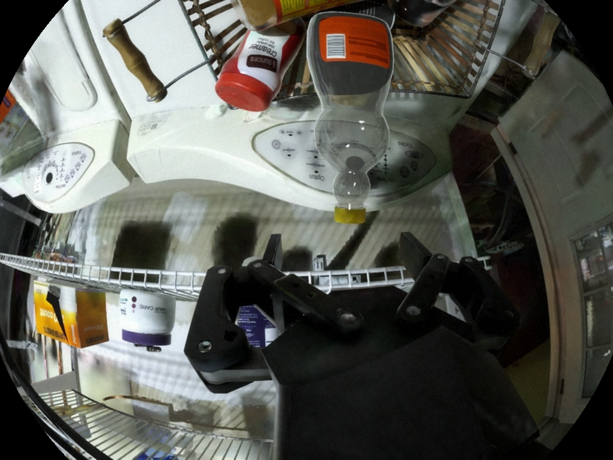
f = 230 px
Q: How far into the scene is point column 207, row 164, counting from the camera in centimeters?
A: 38.3 centimetres
Q: How far into the scene is the orange box located at column 60, row 299, counting from the camera in centimeters?
A: 24.8 centimetres
Q: How far into the scene is the clear bottle located at column 363, row 78, counting from the camera in centimeters?
A: 18.7 centimetres
